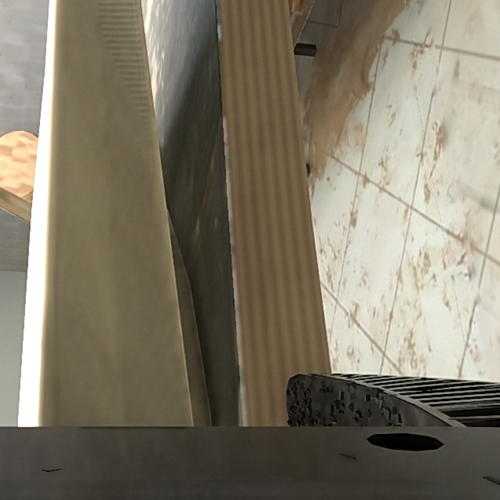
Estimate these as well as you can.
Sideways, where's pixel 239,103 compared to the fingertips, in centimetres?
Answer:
Estimate: 3.0 centimetres right.
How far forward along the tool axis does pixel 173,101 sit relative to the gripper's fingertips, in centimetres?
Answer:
15.8 centimetres ahead.
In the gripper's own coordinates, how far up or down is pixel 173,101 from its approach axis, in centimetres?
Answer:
It's 7.6 centimetres up in the gripper's frame.
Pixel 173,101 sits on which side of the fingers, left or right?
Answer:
Looks like right.
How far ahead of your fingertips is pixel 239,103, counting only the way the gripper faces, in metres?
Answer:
0.077 metres from the fingertips.
